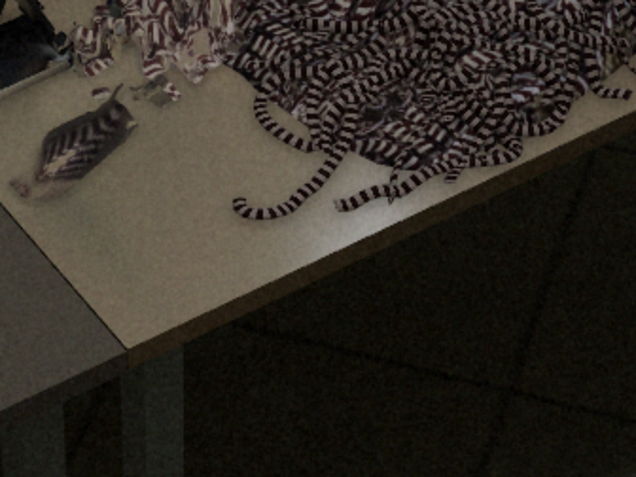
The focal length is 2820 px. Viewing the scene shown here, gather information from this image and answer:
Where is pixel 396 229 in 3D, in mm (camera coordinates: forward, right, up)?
(2439, 68, 7)

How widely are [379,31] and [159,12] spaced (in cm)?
20.6

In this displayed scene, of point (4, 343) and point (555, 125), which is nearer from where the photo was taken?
point (4, 343)

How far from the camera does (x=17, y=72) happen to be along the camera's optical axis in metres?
2.539

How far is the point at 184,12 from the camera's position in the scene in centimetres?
261.0

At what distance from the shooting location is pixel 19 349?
91.17 inches

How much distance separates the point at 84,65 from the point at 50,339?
339 millimetres

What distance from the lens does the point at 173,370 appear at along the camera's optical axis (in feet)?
8.010

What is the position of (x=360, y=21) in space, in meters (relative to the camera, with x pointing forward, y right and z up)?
(2.574, 0.039, 0.198)

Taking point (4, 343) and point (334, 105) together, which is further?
point (334, 105)

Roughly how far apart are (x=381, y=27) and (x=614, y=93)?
220 millimetres

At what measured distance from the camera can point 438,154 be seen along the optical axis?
2484 millimetres

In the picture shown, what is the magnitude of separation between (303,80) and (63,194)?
253 millimetres

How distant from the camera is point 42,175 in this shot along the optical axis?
2454 mm

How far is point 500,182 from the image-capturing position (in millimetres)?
2489

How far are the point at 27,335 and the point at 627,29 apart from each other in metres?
0.647

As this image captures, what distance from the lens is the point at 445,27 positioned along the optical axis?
2.532 m

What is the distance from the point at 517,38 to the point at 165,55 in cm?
32.1

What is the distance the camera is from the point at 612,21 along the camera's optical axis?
8.475 ft

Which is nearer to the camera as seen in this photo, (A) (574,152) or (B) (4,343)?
(B) (4,343)

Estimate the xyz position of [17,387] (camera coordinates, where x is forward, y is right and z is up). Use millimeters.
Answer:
(2286, -243, -121)
